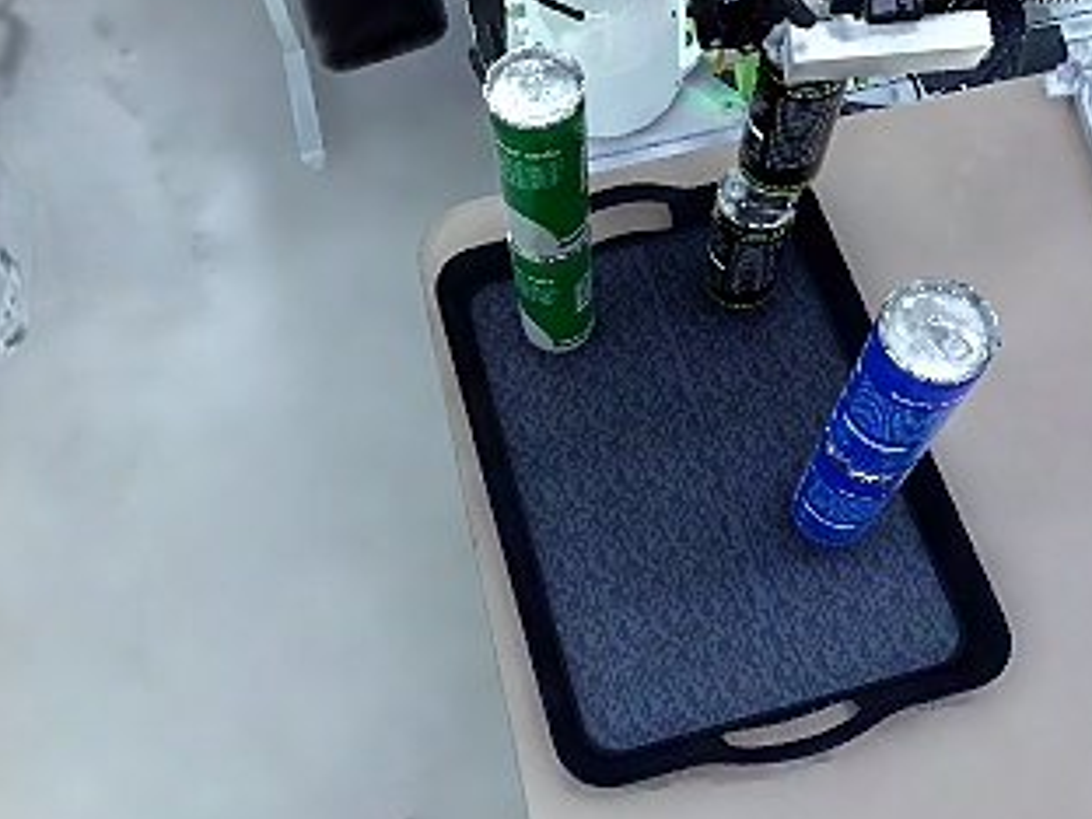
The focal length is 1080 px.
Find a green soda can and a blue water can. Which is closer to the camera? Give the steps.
Green soda can: pixel (526, 169), depth: about 57.9 cm
Blue water can: pixel (834, 516), depth: about 65.5 cm
Compare the depths: 57.9 < 65.5
Answer: green soda can
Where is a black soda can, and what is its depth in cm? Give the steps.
Pixel: (754, 229)
Opposite edges: (710, 230), (783, 251)
Size in the image = sqrt((783 - 710)^2 + (251 - 230)^2) = 76 px
Actual size: about 4.9 cm
Distance = focal length * actual size / size in the image = 1080 * 4.9 / 76 = 69.6 cm
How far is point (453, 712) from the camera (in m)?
1.595
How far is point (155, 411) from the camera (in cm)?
183.3
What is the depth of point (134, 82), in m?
2.109
